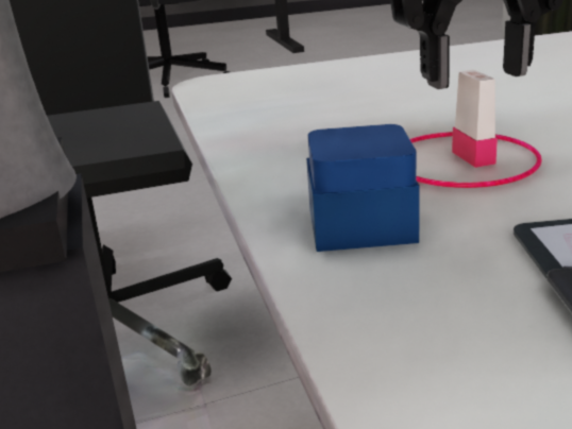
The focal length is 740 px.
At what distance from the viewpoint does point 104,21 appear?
1736mm

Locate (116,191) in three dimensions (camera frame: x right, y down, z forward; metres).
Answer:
(-0.328, -0.044, 1.457)

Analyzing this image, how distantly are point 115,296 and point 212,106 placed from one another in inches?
41.94

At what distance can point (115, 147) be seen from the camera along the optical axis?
1507 millimetres

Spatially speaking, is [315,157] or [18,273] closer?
[315,157]

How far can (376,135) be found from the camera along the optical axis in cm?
44.9

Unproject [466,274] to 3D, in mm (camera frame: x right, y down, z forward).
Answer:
(99, 33, 398)

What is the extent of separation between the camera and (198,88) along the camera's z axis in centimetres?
81.0

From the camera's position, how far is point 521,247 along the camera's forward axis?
1.382 ft

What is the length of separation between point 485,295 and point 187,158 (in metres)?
1.14

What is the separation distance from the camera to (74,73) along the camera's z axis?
5.781 feet

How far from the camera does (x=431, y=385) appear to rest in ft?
1.03

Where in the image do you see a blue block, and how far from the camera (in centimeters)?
[380, 173], 41.7 centimeters

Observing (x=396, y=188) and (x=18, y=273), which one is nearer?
(x=396, y=188)

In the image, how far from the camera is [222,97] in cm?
77.2

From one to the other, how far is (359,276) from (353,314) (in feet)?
0.13

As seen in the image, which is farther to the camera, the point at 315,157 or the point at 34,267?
the point at 34,267

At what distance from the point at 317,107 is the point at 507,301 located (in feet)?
1.25
